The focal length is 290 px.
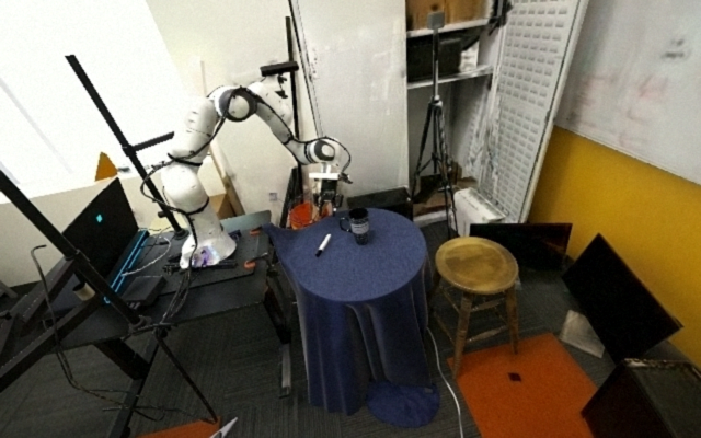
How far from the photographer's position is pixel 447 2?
1.667 metres

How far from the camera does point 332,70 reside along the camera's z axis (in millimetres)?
1707

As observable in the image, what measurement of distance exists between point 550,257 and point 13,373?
2113 mm

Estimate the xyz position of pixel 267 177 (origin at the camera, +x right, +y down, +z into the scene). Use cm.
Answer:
(-65.6, -32.6, 232.9)

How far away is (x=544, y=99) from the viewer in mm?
1538

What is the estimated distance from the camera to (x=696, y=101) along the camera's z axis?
3.631 feet

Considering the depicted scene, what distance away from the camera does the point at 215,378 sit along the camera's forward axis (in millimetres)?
1683

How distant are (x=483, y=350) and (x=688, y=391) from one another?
0.764 metres

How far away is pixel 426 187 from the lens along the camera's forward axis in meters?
2.696

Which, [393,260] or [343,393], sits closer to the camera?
[393,260]

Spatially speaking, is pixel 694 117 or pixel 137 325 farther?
pixel 694 117

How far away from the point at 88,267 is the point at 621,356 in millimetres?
2043

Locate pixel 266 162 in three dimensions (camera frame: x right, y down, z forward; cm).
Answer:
(-64.4, -43.4, 225.6)

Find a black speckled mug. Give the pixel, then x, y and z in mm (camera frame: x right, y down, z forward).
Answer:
(358, 231), at (35, 54, 1254)

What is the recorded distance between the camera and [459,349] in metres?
1.401

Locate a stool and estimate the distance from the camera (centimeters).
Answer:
(487, 269), 129.0 centimeters

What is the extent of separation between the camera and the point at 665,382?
0.971 m

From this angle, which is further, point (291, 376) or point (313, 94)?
point (313, 94)

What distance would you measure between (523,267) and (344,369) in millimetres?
1227
